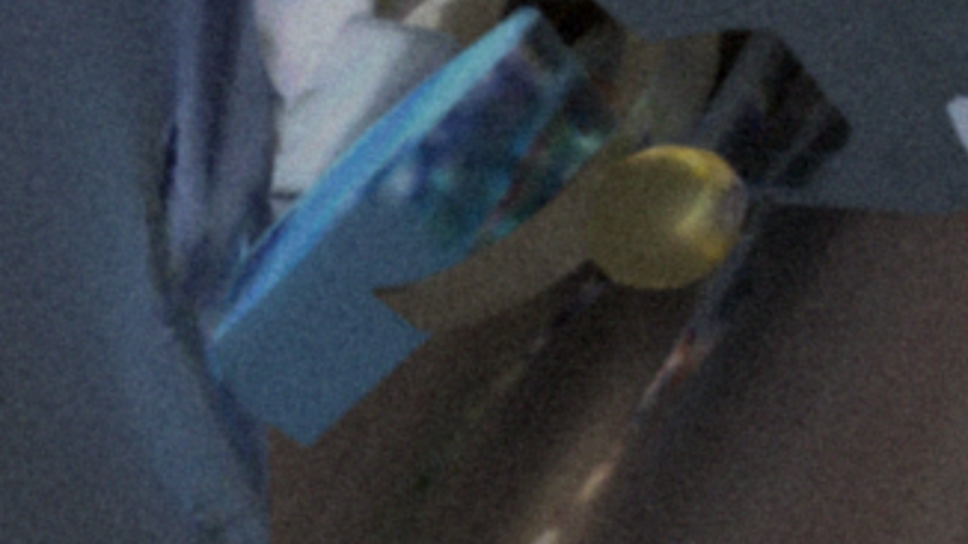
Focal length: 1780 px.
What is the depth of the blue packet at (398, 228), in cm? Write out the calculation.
Actual span ≈ 17.6 cm
Endpoints: (237, 398), (569, 50)
Apparent span = √((569 − 237)² + (398 − 50)²) = 481 px
Depth = focal length × actual span ÷ apparent span = 1780 × 17.6 ÷ 481 = 65.1 cm
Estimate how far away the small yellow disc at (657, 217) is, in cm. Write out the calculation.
Actual span ≈ 5.4 cm
Endpoints: (584, 217), (744, 217)
Apparent span = 744 − 584 = 160 px
Depth = focal length × actual span ÷ apparent span = 1780 × 5.4 ÷ 160 = 60.1 cm
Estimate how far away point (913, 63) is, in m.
0.508
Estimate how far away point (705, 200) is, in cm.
56.9
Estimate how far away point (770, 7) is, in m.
0.519
